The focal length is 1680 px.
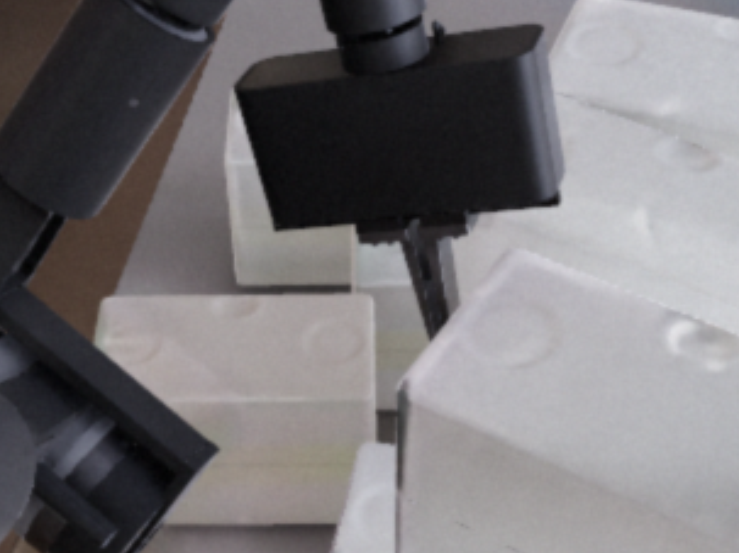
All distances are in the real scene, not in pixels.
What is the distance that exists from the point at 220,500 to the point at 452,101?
660mm

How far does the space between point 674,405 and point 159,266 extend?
904 mm

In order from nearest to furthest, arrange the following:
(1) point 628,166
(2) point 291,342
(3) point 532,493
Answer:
(3) point 532,493, (1) point 628,166, (2) point 291,342

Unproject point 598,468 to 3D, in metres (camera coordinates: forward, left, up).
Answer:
(0.751, -0.102, -0.086)

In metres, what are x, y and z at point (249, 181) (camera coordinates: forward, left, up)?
(1.498, 0.107, 0.085)

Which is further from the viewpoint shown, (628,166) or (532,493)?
(628,166)

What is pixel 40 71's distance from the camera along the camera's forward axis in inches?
29.23

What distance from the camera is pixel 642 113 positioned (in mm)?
1024

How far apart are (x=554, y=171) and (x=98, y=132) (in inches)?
8.34

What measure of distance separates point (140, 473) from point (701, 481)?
0.844ft

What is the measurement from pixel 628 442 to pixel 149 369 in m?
0.606

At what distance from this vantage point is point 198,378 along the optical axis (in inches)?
50.67

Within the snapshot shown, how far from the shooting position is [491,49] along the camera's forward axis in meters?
0.768

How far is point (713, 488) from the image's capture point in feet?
2.437

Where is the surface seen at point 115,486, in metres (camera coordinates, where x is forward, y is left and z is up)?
(0.778, 0.118, -0.098)

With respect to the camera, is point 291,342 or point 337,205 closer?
point 337,205

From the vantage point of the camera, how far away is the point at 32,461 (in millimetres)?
694

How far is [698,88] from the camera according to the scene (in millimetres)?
1036

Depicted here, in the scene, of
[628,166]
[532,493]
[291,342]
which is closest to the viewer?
[532,493]

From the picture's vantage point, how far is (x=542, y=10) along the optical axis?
6.294 ft

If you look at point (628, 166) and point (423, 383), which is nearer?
point (423, 383)

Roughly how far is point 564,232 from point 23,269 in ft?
1.009

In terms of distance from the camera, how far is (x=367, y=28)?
760 millimetres
